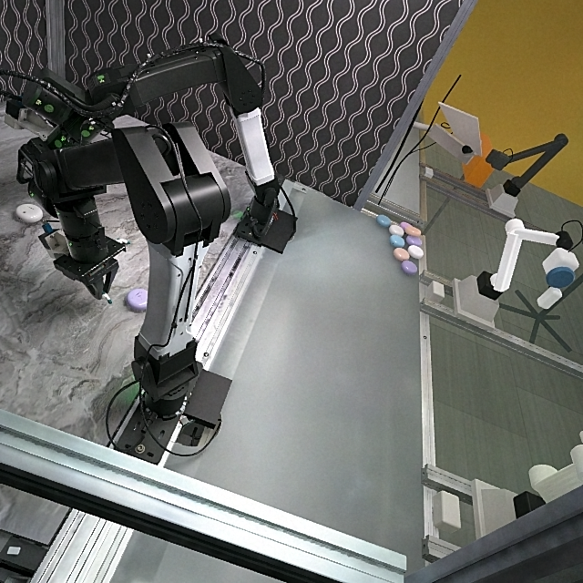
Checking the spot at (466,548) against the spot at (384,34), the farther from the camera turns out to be the spot at (384,34).
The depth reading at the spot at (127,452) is 0.64 meters.
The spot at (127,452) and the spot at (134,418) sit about 0.05 meters from each other.
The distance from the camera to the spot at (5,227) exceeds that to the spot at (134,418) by 0.20 meters.
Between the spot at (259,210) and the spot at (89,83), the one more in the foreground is the spot at (89,83).
